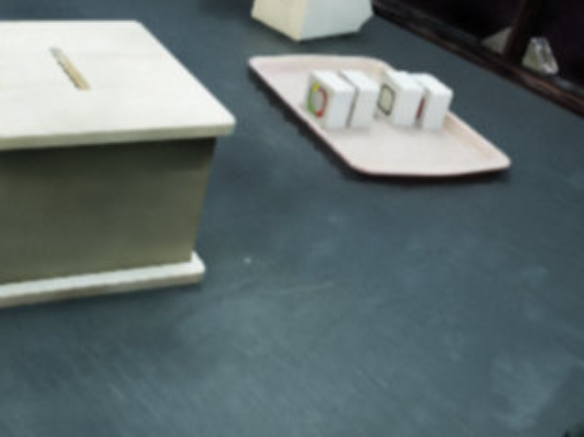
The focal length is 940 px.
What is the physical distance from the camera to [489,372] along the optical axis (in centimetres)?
57.0

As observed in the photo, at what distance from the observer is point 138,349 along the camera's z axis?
0.509 metres

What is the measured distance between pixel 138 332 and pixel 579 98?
584 mm

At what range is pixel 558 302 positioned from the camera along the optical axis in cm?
65.2

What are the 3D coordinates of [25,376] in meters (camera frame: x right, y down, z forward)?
(-0.135, 0.081, 0.470)

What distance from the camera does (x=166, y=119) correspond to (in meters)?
0.504

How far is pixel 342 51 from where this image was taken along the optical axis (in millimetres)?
977

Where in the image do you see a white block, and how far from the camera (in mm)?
[276, 4], 971 mm

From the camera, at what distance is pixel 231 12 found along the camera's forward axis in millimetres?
1014

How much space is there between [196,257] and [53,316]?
101mm

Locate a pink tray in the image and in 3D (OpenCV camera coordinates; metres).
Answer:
(384, 147), at (0.073, -0.059, 0.793)

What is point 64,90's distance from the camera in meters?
0.507

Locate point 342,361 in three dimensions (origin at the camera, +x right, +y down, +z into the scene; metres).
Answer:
(0.026, 0.079, 0.545)

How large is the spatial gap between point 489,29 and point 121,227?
2.048 feet

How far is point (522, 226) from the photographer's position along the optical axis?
2.405 ft

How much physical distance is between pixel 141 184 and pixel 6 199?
78 millimetres
